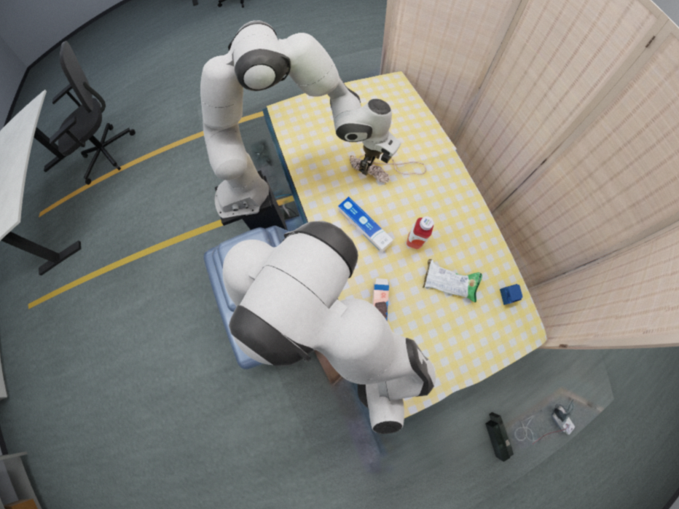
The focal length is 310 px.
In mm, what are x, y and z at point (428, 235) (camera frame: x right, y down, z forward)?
(285, -62, 979)

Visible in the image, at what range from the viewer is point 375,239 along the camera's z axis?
1.090 m

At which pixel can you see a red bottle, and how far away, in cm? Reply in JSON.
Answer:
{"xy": [416, 239], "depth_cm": 103.8}

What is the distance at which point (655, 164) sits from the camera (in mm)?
621

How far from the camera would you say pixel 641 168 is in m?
0.684

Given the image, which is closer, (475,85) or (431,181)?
(431,181)

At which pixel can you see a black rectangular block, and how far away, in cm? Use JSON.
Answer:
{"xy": [500, 448], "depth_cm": 143.4}

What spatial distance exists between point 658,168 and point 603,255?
51.5 centimetres

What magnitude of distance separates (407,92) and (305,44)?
917mm

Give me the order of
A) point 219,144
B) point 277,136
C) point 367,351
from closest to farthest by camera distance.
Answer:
point 367,351, point 219,144, point 277,136

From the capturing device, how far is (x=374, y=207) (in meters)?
1.172

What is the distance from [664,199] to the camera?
0.640 meters

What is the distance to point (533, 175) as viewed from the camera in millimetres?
1213

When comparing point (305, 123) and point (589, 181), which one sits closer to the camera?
point (589, 181)

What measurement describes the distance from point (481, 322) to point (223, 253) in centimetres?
97.9

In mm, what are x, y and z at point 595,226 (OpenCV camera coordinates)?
(1085, -125, 1012)

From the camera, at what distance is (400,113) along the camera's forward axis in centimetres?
130.7

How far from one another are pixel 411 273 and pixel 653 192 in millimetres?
973

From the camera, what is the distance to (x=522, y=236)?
1514 millimetres
